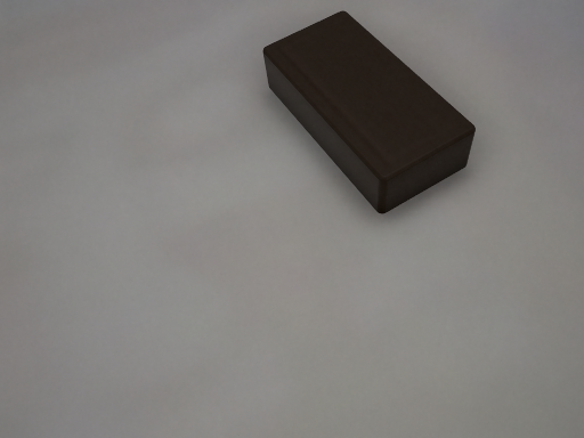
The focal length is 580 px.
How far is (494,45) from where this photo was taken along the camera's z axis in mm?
173

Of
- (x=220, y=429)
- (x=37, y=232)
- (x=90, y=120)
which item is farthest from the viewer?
(x=90, y=120)

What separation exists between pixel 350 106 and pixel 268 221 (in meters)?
0.035

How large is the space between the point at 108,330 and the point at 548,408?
95 millimetres

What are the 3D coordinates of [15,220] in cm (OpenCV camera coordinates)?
(-7.3, 0.0, 15.3)

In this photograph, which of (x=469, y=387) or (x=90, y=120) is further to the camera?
(x=90, y=120)

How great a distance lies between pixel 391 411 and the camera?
0.117 m

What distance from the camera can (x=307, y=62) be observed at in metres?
0.155

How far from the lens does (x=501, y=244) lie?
0.135 metres

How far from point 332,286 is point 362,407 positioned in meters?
0.028

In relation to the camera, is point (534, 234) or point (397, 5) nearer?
point (534, 234)

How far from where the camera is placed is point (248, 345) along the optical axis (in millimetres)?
127

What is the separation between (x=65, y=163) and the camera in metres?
0.163

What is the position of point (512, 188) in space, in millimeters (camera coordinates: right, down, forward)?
(55, -8, 144)

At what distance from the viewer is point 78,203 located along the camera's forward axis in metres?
0.154

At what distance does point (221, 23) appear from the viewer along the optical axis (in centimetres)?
19.1

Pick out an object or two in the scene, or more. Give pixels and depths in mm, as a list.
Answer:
- dark brown block (346, 88): 148 mm

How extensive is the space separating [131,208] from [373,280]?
0.217 ft
